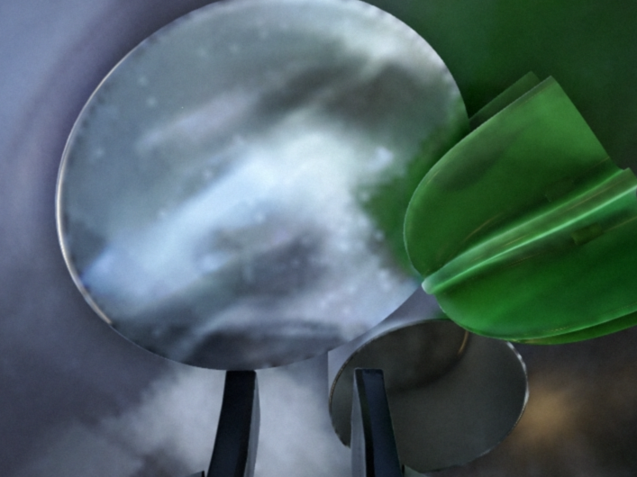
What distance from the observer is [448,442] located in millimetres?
130

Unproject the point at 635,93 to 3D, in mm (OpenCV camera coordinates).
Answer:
(71, -33, 100)

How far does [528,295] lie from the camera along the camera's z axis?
0.087 meters

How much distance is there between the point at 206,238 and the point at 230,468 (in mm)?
44

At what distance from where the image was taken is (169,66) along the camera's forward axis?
6.3cm

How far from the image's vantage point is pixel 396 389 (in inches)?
5.91

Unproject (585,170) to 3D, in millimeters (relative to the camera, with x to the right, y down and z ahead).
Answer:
(49, -13, 82)

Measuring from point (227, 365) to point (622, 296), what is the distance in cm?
7.9

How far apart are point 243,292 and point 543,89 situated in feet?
0.225

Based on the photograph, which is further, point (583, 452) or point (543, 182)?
point (583, 452)

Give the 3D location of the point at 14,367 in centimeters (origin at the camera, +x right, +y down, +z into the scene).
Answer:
(-5.8, 2.5, 8.1)

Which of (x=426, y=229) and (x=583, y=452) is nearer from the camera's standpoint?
(x=426, y=229)

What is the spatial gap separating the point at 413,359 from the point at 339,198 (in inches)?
3.14

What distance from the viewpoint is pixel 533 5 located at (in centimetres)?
8.8

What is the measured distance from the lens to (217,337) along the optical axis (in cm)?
9.5

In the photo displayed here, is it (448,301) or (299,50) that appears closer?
(299,50)

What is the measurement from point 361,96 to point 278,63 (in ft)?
0.054

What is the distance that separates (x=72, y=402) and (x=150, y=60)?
0.255 ft

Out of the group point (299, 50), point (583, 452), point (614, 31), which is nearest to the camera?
point (299, 50)

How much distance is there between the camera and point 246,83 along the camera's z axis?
0.227 ft

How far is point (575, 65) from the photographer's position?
0.324ft

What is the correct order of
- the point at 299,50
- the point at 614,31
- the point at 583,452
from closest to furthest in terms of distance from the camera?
the point at 299,50, the point at 614,31, the point at 583,452

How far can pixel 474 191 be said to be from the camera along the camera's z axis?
88 mm
